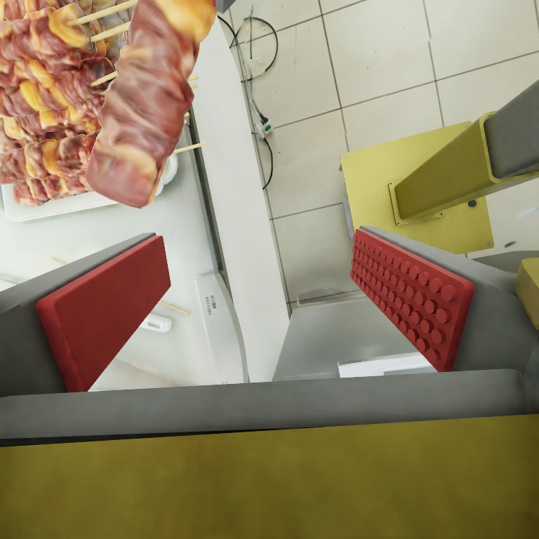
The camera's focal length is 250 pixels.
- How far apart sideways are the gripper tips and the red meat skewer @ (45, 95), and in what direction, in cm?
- Left: 27.8cm
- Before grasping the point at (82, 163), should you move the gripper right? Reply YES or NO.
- NO
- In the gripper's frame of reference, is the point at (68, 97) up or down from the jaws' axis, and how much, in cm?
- Up: 13.1cm
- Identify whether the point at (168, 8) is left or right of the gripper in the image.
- Left
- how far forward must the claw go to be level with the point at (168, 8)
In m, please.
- 0.097m
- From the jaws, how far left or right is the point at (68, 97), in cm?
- Left: 24.8cm
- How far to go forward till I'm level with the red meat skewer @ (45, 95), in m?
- 0.298m
